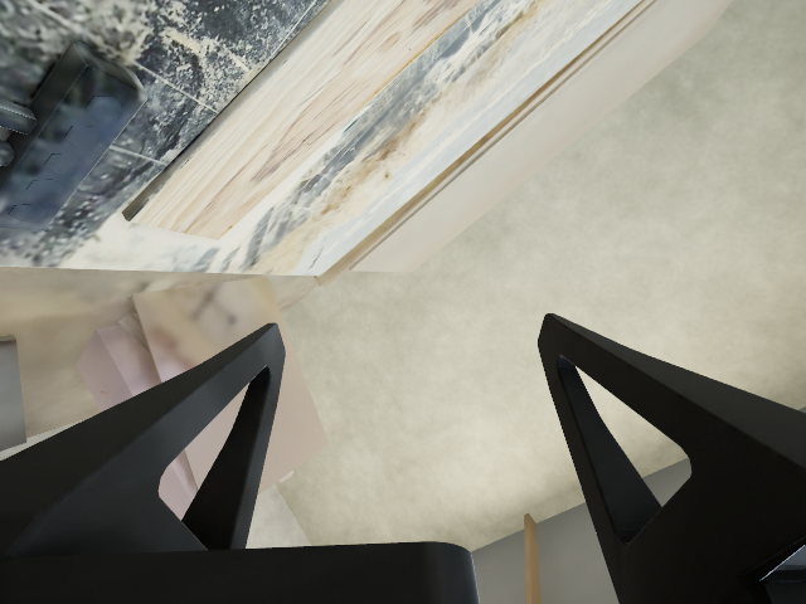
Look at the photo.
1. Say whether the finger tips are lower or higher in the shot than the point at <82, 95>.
lower
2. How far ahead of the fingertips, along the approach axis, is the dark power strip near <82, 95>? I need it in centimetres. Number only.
31.4
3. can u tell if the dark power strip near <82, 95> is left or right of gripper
left
